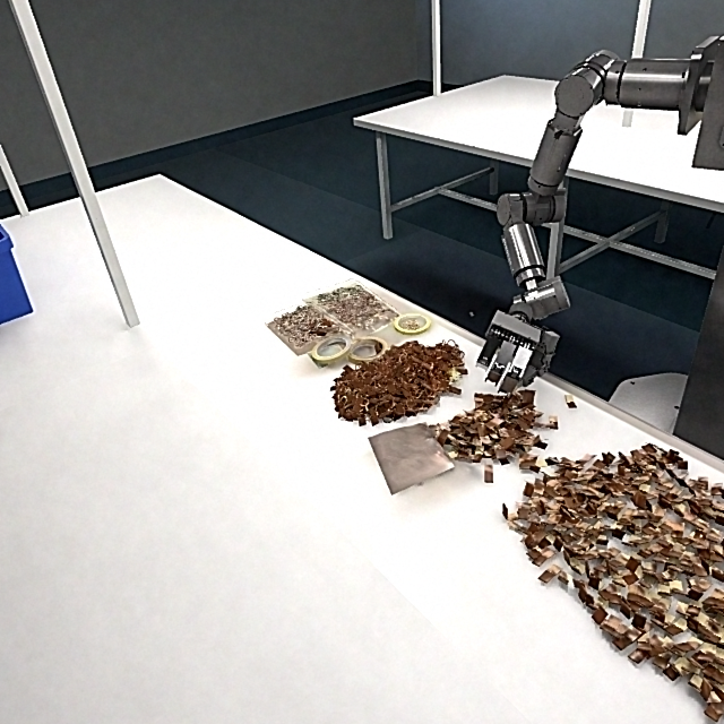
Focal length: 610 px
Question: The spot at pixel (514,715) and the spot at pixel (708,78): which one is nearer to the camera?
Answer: the spot at pixel (514,715)

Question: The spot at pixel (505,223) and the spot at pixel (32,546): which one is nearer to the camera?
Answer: the spot at pixel (32,546)

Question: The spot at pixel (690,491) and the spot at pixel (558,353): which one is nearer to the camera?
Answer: the spot at pixel (690,491)

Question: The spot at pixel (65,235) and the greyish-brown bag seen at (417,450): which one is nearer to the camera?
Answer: the greyish-brown bag seen at (417,450)

